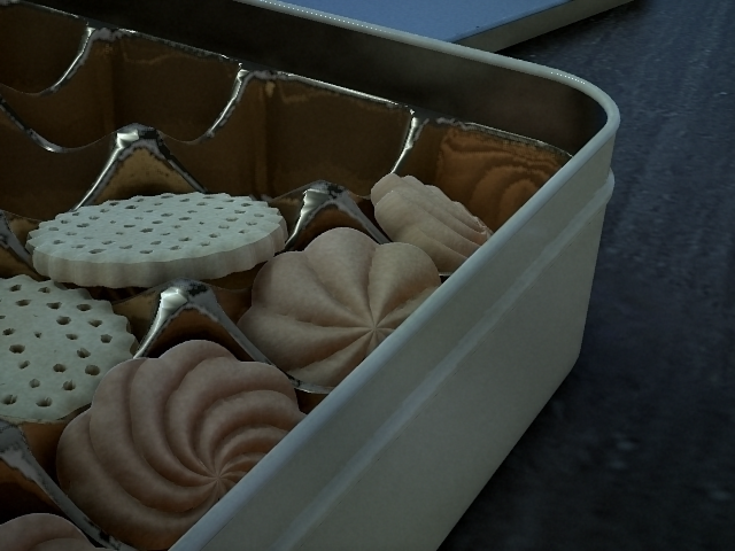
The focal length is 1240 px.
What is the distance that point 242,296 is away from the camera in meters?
0.22

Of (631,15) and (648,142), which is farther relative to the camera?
(631,15)

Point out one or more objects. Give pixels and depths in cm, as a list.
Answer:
- beige cookie box [395,473]: 17.7 cm
- pricked cracker [130,233]: 22.3 cm

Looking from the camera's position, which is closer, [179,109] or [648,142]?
[179,109]

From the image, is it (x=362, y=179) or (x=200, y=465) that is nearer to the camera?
(x=200, y=465)

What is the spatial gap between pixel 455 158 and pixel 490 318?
82mm

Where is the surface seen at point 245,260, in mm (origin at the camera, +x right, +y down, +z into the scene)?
(-21, -3, 215)

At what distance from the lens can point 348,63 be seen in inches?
10.89

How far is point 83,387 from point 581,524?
90 millimetres

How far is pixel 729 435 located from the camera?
244 mm

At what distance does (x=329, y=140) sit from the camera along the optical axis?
0.28 meters

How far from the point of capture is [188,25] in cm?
29.4

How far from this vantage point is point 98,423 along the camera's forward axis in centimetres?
18.0

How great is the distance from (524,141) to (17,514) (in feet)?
0.45

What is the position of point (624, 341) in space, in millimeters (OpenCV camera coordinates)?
(56, 14, 271)

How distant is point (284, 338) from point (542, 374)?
0.05 metres

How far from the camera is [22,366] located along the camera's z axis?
19.4 cm

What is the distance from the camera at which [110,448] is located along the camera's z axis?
0.18m
